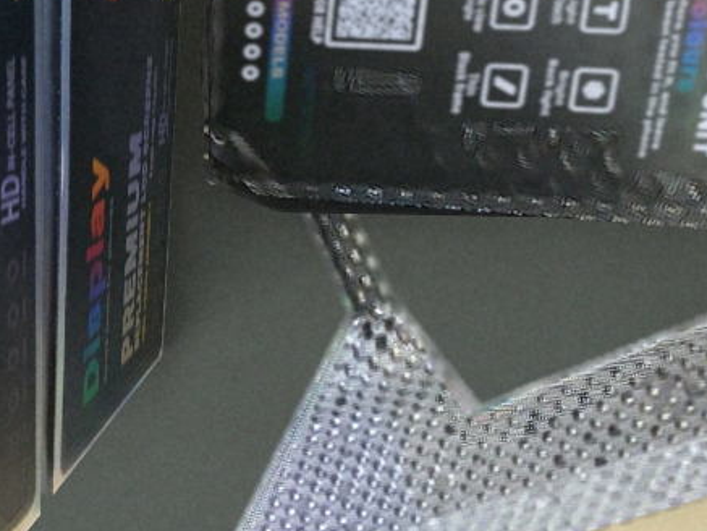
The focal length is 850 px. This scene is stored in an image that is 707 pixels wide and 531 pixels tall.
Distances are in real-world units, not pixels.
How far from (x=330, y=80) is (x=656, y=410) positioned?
6.41 inches

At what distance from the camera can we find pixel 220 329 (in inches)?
11.94

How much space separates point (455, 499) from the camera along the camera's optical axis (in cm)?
31.3

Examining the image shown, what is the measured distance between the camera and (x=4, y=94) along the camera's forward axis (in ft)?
0.533

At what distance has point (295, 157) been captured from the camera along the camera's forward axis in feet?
0.761

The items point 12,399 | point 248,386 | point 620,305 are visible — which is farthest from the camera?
point 248,386

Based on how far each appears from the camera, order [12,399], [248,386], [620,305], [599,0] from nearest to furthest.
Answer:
[12,399]
[599,0]
[620,305]
[248,386]

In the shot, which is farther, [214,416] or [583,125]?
[214,416]

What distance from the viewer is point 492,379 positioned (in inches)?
11.77

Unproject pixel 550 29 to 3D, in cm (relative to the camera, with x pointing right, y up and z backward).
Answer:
(4.9, 5.9, -21.8)

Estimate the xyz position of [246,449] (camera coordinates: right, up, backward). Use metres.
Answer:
(-0.040, -0.069, -0.315)

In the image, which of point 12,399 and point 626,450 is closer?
point 12,399

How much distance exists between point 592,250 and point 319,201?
97 mm

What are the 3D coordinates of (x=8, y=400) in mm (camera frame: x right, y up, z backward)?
(-76, -30, -181)

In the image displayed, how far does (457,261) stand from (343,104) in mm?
83

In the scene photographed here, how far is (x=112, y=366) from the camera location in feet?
0.804

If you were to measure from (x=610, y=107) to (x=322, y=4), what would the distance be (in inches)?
3.07

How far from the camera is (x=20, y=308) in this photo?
0.595 ft

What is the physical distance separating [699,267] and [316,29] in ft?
0.486

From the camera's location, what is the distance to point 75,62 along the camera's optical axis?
187mm

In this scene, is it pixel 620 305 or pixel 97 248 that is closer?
pixel 97 248

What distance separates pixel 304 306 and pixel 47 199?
12.6 cm

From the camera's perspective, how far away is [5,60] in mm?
161
